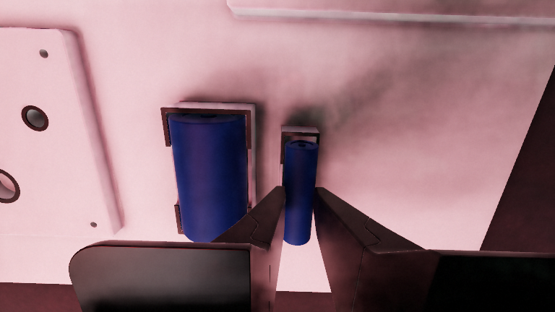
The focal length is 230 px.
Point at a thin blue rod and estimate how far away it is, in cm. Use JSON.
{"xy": [306, 152], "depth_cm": 9.7}
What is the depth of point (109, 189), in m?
0.132
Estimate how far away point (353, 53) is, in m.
0.110
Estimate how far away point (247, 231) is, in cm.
6.4
